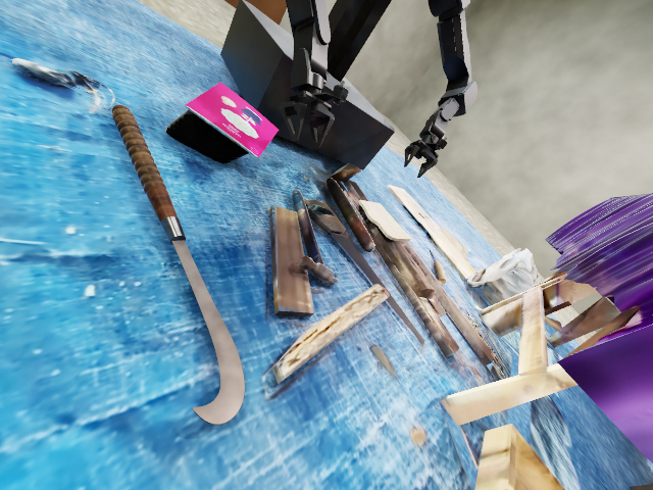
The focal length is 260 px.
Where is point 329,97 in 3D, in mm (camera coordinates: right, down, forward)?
(6, -337, 599)

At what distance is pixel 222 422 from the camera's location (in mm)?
288

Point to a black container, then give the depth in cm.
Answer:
(216, 144), 60.5 cm

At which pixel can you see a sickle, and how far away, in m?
[234,397], 0.313 m

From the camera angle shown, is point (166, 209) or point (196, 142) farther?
point (196, 142)

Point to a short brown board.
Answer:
(296,300)

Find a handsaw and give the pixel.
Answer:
(332, 223)

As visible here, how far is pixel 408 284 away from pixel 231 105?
2.222 ft

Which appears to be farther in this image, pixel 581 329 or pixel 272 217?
pixel 581 329

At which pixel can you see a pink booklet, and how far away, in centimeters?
[223,105], 63.7 centimeters

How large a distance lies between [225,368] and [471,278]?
1.096m

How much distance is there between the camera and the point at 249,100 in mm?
886

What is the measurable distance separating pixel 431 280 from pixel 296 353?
2.079ft

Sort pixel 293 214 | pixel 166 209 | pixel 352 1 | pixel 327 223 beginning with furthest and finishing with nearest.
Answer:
pixel 352 1, pixel 327 223, pixel 293 214, pixel 166 209

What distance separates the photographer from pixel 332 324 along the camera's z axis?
1.577ft

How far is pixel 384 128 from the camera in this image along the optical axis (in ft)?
3.482

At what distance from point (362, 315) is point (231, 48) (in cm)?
111.5

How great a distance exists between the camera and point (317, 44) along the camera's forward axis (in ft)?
1.921

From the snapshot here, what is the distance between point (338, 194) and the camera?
86.5 centimetres

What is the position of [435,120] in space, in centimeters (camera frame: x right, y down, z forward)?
(40.7, -46.4, 98.0)

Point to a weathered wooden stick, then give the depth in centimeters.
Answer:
[282,370], 37.1 centimeters

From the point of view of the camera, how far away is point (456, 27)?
96.2 cm

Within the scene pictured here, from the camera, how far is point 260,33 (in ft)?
2.801
